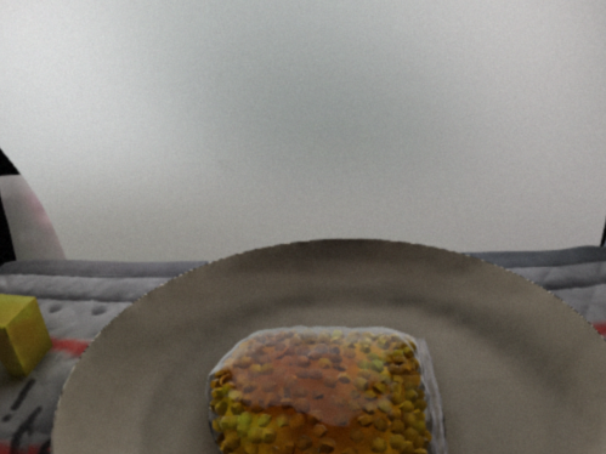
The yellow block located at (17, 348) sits 14cm from the camera.
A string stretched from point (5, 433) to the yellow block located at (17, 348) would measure 4cm.
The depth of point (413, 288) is 21cm.
